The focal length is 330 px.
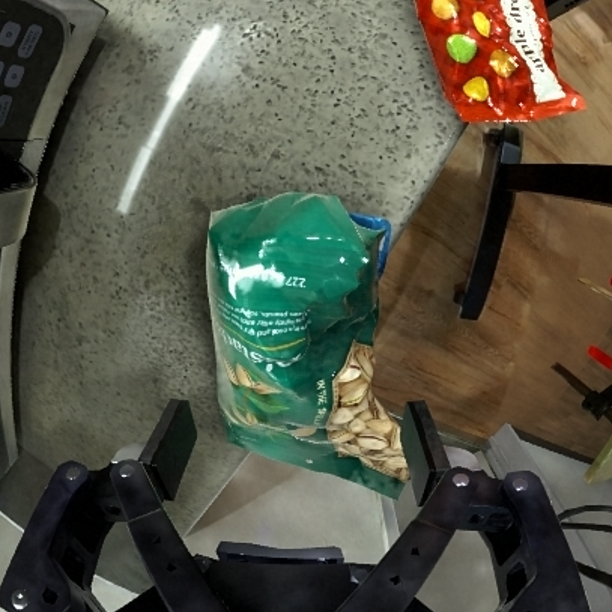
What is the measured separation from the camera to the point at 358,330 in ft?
0.59

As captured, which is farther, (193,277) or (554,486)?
(554,486)

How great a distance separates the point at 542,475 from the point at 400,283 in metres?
1.05

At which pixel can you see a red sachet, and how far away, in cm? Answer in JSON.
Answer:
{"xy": [469, 17], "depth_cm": 11.5}

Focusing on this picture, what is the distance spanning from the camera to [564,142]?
87.3 centimetres

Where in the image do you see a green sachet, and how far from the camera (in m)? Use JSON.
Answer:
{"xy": [275, 394], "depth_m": 0.169}

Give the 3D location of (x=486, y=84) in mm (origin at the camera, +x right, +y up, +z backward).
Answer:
(102, 122, -138)

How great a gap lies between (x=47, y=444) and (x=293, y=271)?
394 millimetres

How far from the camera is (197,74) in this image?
0.16m

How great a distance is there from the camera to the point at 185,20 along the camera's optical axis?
141mm

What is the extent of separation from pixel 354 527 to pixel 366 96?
65.7 cm

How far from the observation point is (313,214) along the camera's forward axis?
14.0cm

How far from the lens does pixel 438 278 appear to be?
1.10 m

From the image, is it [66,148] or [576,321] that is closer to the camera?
[66,148]

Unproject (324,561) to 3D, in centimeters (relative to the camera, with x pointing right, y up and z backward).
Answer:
(0.4, -7.2, -7.5)

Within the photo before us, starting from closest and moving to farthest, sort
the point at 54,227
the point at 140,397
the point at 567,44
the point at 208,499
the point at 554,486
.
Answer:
1. the point at 54,227
2. the point at 140,397
3. the point at 208,499
4. the point at 567,44
5. the point at 554,486

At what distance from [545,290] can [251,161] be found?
1361 mm

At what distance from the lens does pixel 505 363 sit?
1235 mm

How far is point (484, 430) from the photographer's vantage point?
1388mm
